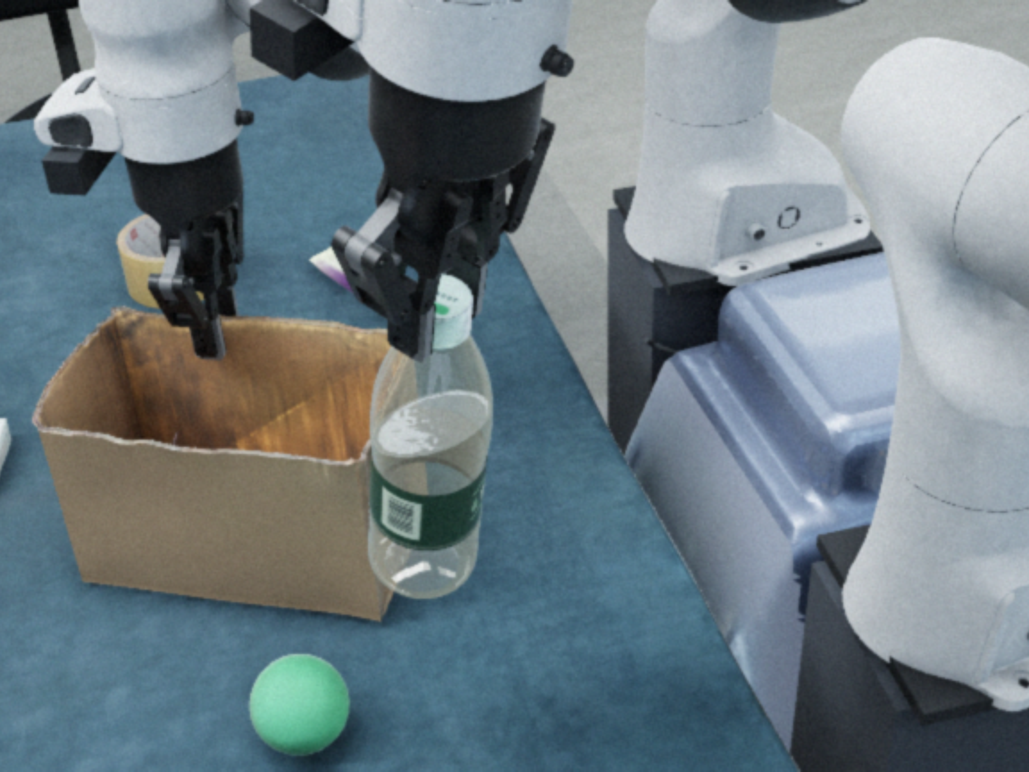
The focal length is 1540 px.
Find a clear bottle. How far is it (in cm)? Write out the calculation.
Pixel: (418, 485)
Endpoints: (369, 465), (485, 467)
Apparent span = √((485 - 369)² + (467 - 465)²) = 116 px
Actual span ≈ 6.2 cm
Depth = focal length · actual span / apparent span = 1540 · 6.2 / 116 = 82.3 cm
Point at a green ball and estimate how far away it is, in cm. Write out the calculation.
Pixel: (302, 717)
Endpoints: (300, 654), (300, 755)
Apparent span = 755 - 654 = 101 px
Actual span ≈ 6.3 cm
Depth = focal length · actual span / apparent span = 1540 · 6.3 / 101 = 96.1 cm
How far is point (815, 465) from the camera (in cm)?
120.9
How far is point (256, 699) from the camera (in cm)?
97.7
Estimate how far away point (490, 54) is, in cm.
59.5
